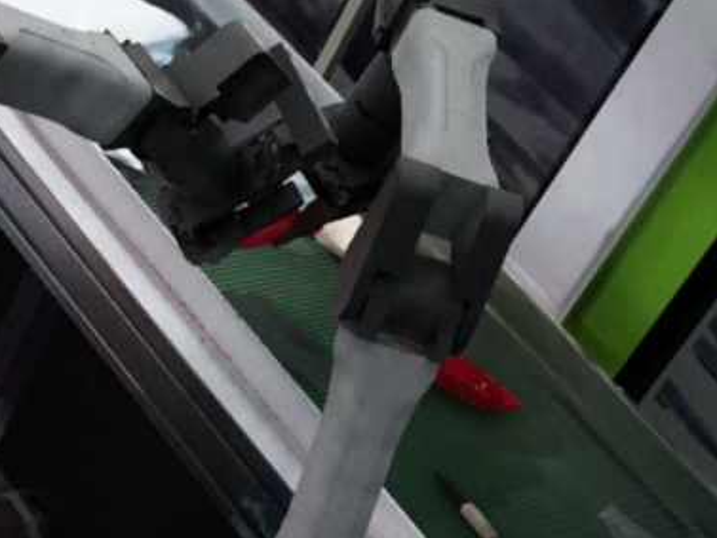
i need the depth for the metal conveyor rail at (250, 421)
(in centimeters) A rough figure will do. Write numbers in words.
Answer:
one hundred eighty-three centimetres
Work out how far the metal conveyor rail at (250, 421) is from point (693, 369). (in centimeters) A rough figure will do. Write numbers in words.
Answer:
forty-eight centimetres
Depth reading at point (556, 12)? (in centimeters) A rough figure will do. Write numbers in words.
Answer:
two hundred twelve centimetres
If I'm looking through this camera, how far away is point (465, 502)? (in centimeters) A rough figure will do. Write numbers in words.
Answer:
one hundred eighty-five centimetres
